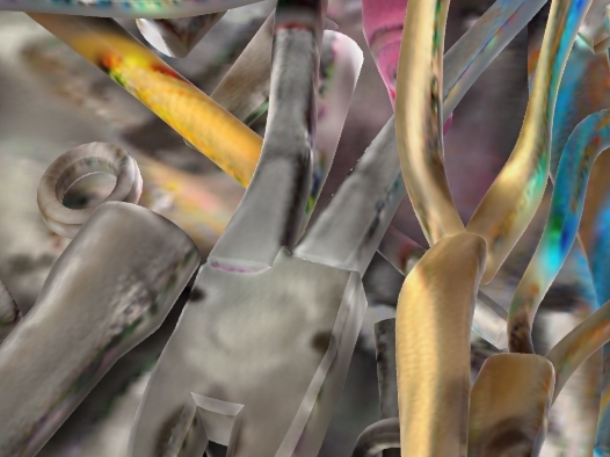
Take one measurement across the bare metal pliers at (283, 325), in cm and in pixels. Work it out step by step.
True size ~ 2.9 cm
Edges: (189, 293), (353, 349)
Size in the image = sqrt((353 - 189)**2 + (349 - 293)**2) = 173 px
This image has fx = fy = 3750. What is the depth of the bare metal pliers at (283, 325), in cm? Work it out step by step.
Depth = focal length * true size / size in the image = 3750 * 2.9 / 173 = 62.9 cm
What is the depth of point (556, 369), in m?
0.571
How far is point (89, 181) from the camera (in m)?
0.676
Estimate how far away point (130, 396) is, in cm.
63.7
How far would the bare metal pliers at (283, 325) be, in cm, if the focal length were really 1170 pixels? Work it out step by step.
Depth = focal length * true size / size in the image = 1170 * 2.9 / 173 = 19.6 cm
